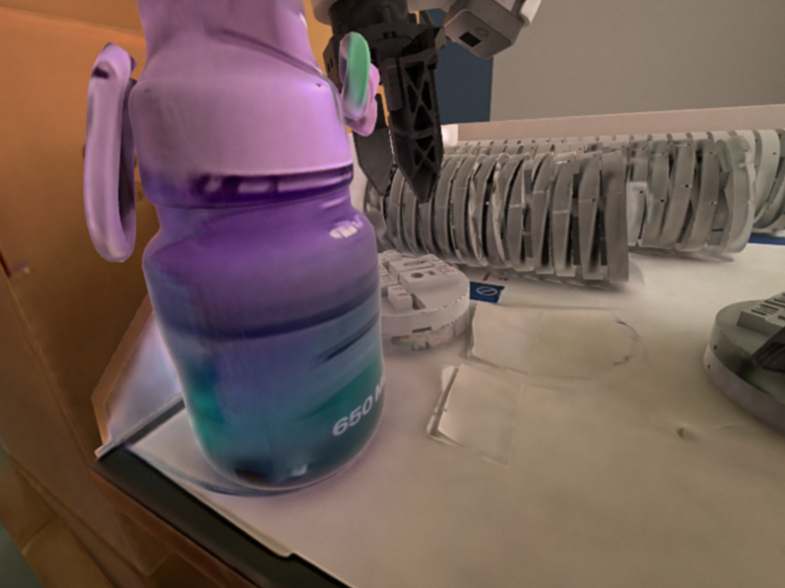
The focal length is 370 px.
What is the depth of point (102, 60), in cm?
10.4
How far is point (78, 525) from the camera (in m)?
0.366
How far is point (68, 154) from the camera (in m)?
0.217
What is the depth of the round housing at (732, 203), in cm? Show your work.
Real span ≈ 10.1 cm
Edges: (728, 253), (738, 136)
Span in pixels = sqrt((738 - 728)^2 + (253 - 136)^2) = 117 px
Depth = focal length * real span / span in pixels = 370 * 10.1 / 117 = 31.9 cm
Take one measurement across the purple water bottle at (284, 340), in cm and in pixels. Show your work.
Real span ≈ 7.7 cm
Edges: (168, 353), (381, 330)
Span in pixels = sqrt((381 - 168)^2 + (353 - 330)^2) = 214 px
